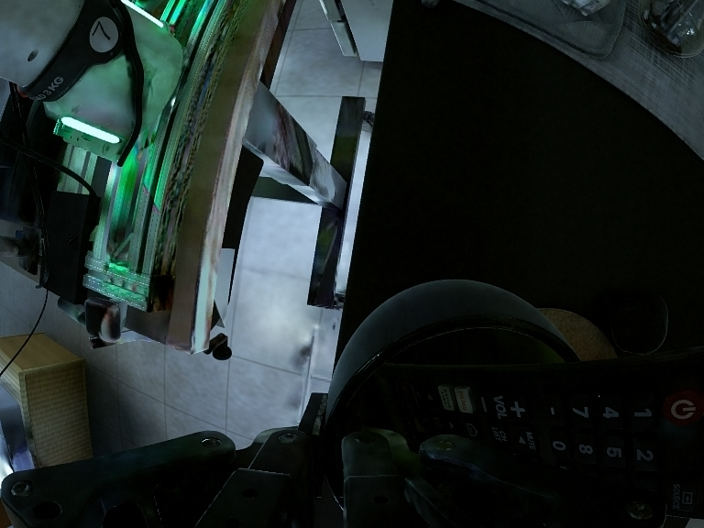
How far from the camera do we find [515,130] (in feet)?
0.89

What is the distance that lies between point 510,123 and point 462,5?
14.9 cm

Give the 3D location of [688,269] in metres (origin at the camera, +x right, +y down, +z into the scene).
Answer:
(0.337, 0.005, 0.230)

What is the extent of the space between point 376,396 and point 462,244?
15.6 centimetres

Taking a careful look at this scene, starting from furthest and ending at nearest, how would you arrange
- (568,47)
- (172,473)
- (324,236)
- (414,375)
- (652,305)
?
(324,236) > (568,47) > (652,305) > (414,375) > (172,473)

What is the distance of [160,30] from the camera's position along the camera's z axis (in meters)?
0.28

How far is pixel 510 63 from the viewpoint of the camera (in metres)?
0.27

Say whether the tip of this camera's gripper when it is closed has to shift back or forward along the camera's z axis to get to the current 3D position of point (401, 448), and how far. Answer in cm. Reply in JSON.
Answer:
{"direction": "back", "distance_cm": 3.9}

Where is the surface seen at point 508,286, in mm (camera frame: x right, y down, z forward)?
(132, 19, 272)

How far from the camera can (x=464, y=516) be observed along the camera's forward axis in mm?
27

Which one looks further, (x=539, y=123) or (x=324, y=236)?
(x=324, y=236)

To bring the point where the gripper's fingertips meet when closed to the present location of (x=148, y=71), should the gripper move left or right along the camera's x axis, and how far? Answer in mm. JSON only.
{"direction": "left", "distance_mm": 197}

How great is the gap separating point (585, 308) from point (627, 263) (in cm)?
6.2

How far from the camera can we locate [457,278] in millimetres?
281

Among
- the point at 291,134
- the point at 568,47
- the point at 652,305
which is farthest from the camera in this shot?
the point at 291,134

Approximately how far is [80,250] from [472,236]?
1.427 feet

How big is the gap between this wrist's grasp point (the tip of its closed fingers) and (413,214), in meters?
0.20

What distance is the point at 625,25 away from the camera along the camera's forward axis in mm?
240

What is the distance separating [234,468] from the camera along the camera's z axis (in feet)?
0.23

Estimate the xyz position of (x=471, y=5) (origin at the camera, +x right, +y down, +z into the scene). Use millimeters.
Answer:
(126, -272, 279)

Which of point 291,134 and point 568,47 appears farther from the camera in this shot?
point 291,134

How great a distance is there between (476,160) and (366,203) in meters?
0.10

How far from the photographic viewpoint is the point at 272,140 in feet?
1.55

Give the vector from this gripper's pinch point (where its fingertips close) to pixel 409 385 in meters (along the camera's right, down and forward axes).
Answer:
(0.031, -0.006, 0.019)

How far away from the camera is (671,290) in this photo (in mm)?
235

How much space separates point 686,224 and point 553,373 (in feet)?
1.09

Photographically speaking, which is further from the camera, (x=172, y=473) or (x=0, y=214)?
(x=0, y=214)
